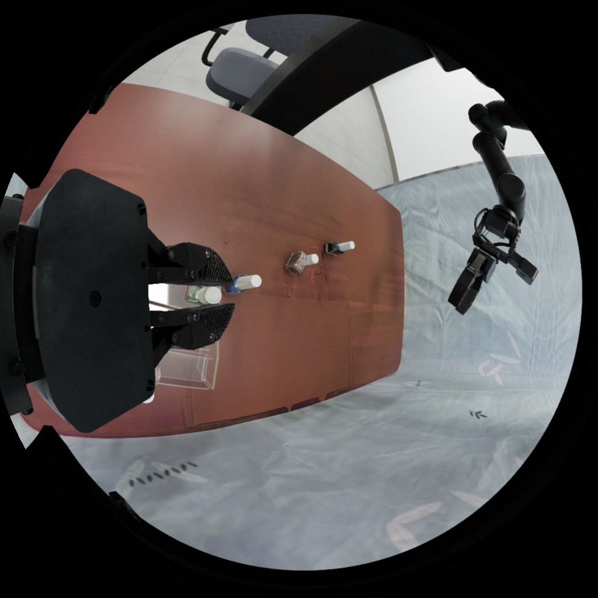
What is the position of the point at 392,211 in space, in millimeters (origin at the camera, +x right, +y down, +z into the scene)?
(337, -314, 681)

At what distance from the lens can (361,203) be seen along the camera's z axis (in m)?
0.55

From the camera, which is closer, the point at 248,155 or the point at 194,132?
the point at 194,132

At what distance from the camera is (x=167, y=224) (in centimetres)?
25.5

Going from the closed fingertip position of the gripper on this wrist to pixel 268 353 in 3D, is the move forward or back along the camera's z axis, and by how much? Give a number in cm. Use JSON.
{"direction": "forward", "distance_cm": 17.1}

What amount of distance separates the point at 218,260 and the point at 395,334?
654 millimetres

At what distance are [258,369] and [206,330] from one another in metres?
0.23

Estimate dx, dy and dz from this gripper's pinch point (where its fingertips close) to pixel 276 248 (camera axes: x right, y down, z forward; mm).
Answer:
(32, -86, 182)

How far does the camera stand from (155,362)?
0.09 metres

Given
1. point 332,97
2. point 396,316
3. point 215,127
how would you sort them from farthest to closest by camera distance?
point 396,316 > point 332,97 > point 215,127

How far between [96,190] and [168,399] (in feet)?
1.00

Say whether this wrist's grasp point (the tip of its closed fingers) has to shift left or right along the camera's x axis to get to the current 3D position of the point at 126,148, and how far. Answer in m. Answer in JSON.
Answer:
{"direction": "left", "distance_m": 0.192}

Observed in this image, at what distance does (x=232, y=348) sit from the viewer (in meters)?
0.32

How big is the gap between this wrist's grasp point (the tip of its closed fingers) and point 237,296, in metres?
0.14

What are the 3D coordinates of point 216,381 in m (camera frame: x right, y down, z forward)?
(-0.129, 0.129, 0.302)

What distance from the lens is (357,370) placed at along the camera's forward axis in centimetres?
52.9

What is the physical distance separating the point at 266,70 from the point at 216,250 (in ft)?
3.57

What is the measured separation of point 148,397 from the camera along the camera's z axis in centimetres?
6.3

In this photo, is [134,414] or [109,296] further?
[134,414]

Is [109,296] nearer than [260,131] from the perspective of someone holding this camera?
Yes

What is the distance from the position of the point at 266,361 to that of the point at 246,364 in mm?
39

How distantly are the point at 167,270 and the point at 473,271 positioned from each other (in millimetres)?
462

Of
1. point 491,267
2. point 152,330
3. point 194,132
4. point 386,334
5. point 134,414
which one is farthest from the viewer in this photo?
point 386,334

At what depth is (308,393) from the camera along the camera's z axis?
422mm

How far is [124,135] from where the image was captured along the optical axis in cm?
18.5

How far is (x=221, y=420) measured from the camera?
302mm

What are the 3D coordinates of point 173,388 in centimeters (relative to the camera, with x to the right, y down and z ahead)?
(-18.2, 13.0, 25.8)
